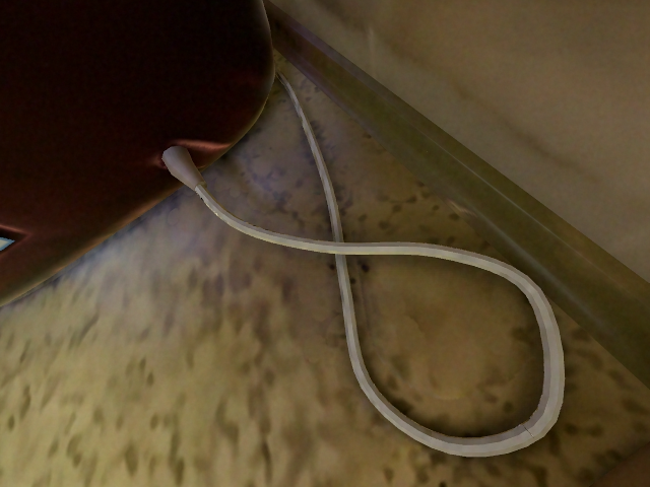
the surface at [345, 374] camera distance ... 12.8cm
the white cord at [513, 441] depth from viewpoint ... 9.5cm
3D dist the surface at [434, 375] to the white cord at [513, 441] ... 3.3cm
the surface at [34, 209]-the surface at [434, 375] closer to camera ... the surface at [434, 375]
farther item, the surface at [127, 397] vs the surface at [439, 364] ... the surface at [127, 397]
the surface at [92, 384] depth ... 16.1cm
